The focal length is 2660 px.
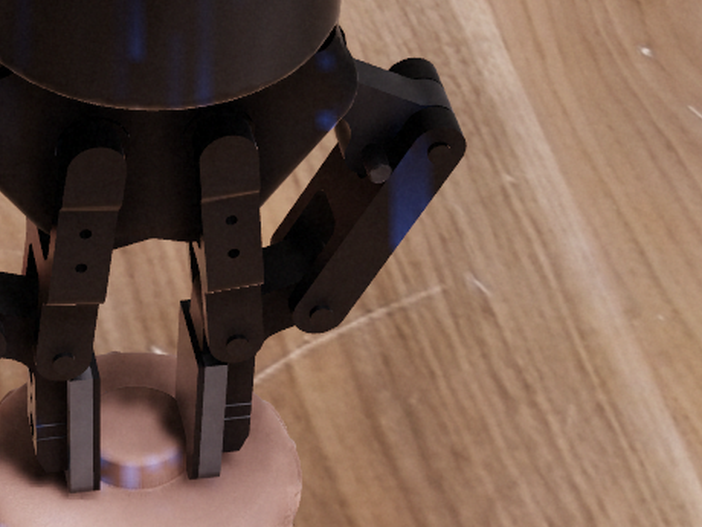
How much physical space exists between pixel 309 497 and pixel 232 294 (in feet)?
0.450

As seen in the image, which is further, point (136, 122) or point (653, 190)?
point (653, 190)

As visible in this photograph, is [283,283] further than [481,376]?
No

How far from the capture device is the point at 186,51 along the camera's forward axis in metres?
0.484

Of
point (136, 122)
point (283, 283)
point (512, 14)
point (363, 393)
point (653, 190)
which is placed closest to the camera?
point (136, 122)

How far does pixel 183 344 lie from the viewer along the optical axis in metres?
0.590

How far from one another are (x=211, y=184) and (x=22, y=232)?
238 millimetres

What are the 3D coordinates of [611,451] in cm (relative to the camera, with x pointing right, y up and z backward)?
(6.9, -5.0, -70.7)

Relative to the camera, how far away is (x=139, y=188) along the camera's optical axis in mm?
538

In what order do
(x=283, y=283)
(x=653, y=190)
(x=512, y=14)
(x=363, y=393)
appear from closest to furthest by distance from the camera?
(x=283, y=283) → (x=363, y=393) → (x=653, y=190) → (x=512, y=14)

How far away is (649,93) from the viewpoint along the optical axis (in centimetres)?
82.9

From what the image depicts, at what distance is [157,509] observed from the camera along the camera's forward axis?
1.946 feet

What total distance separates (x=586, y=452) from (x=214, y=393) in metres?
0.157

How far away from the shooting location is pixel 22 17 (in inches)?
19.15

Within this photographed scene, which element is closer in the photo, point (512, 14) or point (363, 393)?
point (363, 393)

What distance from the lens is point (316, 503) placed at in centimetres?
68.5

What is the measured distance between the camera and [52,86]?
0.493 meters

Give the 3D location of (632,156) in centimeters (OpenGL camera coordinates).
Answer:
(8.5, 3.2, -80.4)

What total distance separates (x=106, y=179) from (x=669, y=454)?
236mm

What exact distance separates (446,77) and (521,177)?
0.053 meters

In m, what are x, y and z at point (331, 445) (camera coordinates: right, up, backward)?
(-0.005, -0.048, -0.701)

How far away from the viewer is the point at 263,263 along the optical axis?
550mm

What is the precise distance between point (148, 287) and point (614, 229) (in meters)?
0.138
